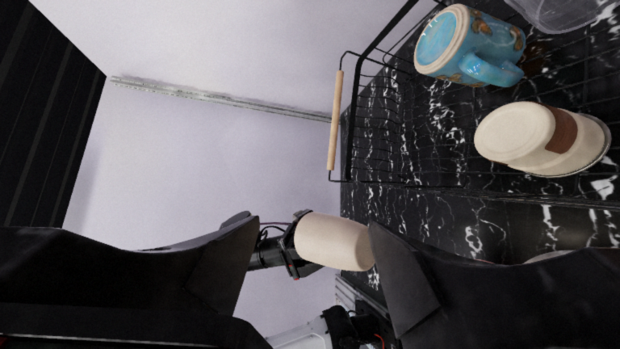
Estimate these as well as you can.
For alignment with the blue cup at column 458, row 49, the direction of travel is right.
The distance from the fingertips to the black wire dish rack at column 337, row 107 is 15 inches.
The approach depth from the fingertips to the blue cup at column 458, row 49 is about 8 inches.
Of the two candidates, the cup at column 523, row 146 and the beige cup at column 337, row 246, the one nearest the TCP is the beige cup.
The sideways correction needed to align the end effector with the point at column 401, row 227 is 9 inches right.
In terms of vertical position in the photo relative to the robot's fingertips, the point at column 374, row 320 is further down.
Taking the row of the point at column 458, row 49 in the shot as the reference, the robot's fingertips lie below it.
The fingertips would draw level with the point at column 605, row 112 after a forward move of 5 inches.
